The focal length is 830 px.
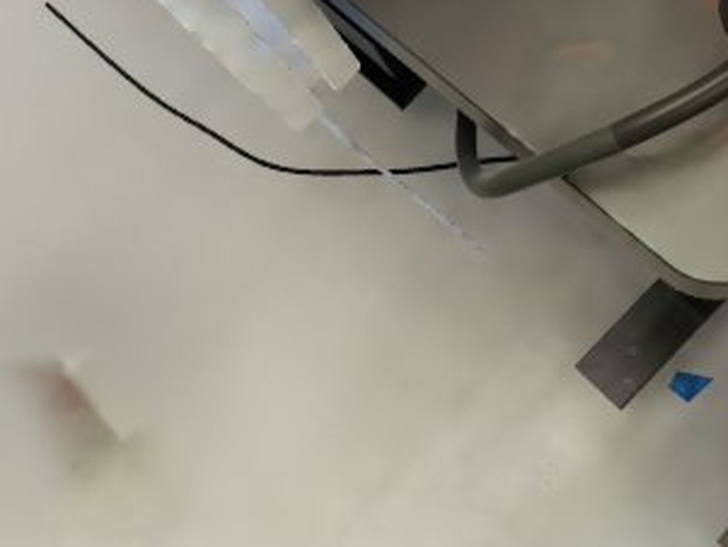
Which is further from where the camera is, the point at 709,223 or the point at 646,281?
the point at 646,281

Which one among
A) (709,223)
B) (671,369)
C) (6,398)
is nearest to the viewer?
(709,223)

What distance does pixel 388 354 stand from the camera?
1.003 m

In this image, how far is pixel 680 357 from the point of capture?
0.887 meters

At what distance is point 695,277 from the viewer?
18.5 centimetres

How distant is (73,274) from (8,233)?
0.131m

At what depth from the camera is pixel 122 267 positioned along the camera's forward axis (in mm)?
1160

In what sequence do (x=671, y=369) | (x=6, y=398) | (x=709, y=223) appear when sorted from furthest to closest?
1. (x=6, y=398)
2. (x=671, y=369)
3. (x=709, y=223)

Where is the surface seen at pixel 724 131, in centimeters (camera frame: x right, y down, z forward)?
(8.6, -3.4, 19.1)

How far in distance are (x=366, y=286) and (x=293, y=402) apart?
0.553 feet

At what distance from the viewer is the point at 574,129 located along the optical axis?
0.671 ft

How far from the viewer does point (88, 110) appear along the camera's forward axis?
124.3cm

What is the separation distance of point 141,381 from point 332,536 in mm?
330

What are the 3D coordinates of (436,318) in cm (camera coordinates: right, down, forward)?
(8.9, 5.4, 99.4)

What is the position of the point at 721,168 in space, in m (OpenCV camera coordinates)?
(0.085, -0.025, 0.189)

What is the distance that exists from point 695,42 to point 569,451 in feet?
2.507

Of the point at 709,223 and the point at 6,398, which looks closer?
the point at 709,223

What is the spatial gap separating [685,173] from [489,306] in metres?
0.789

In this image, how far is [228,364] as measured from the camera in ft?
3.516

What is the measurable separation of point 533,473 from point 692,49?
773mm

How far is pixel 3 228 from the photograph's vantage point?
1.241m

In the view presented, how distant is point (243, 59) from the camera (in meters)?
0.246
